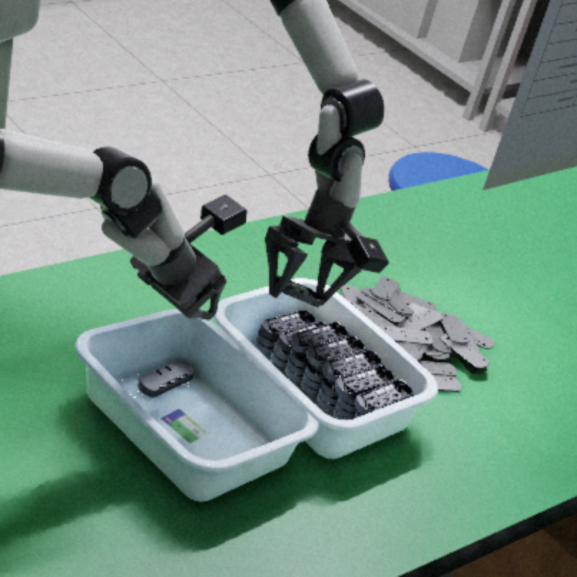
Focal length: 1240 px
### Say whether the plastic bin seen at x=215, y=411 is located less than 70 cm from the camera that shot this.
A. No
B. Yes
A

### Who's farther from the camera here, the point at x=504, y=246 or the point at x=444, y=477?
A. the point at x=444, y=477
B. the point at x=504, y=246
B

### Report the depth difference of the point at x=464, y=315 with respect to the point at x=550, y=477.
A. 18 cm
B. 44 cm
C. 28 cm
C

